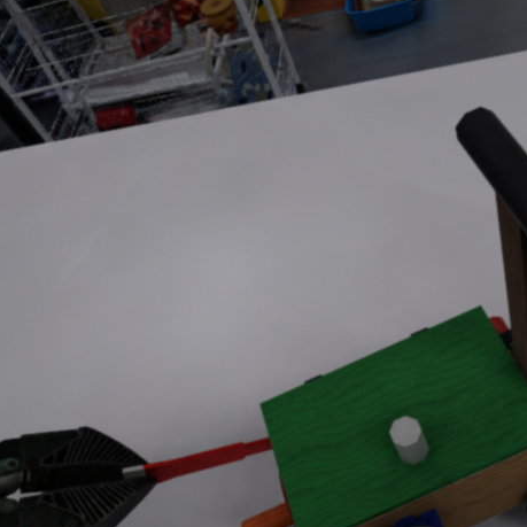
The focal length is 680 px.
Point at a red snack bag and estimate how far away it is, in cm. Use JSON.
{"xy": [142, 32], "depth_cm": 171.4}
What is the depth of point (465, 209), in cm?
62.6
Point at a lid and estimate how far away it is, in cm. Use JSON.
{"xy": [377, 438], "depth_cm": 38.2}
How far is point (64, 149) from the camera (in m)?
0.845
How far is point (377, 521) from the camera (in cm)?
36.5
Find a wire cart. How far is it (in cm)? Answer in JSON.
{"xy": [273, 83], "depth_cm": 177.3}
